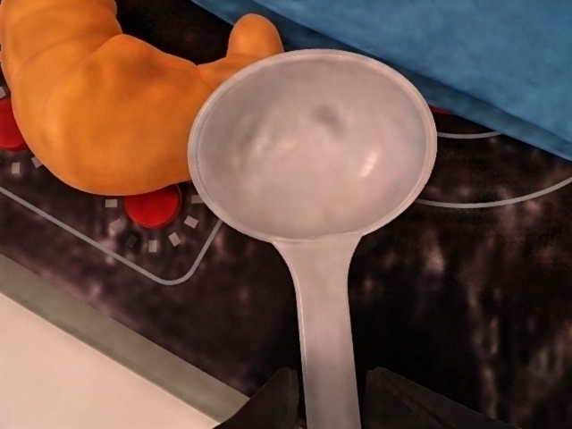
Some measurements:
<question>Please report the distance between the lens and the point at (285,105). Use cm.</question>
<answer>10.4 cm.</answer>
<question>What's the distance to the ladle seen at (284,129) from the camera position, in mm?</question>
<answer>106 mm.</answer>
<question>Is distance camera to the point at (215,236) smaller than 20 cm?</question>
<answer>Yep.</answer>
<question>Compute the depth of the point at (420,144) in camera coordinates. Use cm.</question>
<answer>10.0 cm.</answer>
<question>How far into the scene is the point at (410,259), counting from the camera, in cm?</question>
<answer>12.2 cm.</answer>
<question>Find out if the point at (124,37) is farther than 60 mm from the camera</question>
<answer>Yep.</answer>
